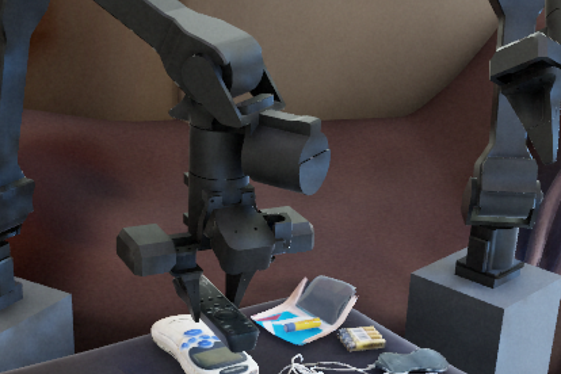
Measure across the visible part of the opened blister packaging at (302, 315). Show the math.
Physical span ~ 10.6 cm
Edge pixels: (275, 335), (348, 283)
Span in pixels = sqrt((348 - 275)**2 + (335 - 283)**2) = 90 px
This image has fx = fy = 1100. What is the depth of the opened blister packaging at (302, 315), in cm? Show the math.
Distance = focal length * physical span / span in pixels = 1100 * 10.6 / 90 = 129.6 cm
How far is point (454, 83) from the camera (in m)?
1.956
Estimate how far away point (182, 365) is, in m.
1.122
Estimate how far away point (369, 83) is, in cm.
193.2
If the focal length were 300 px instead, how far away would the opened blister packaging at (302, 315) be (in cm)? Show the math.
Distance = focal length * physical span / span in pixels = 300 * 10.6 / 90 = 35.3 cm
